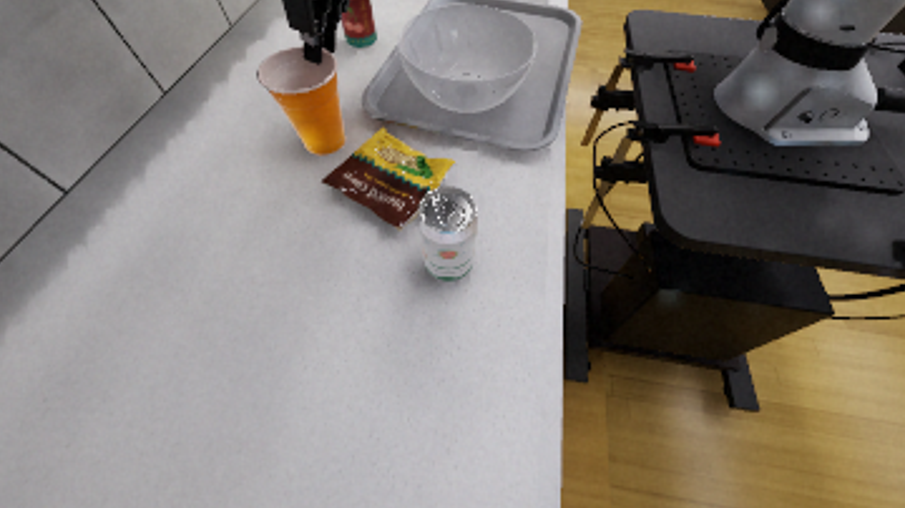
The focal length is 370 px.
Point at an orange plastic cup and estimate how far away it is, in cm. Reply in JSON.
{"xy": [305, 84], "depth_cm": 49.7}
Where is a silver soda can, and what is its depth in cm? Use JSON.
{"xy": [456, 240], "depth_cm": 34.0}
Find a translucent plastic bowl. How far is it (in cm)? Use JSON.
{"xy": [471, 61], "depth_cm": 63.2}
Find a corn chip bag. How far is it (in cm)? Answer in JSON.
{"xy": [390, 169], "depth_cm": 47.0}
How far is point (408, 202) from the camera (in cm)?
44.7
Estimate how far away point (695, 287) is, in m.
0.799
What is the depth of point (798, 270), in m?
0.829
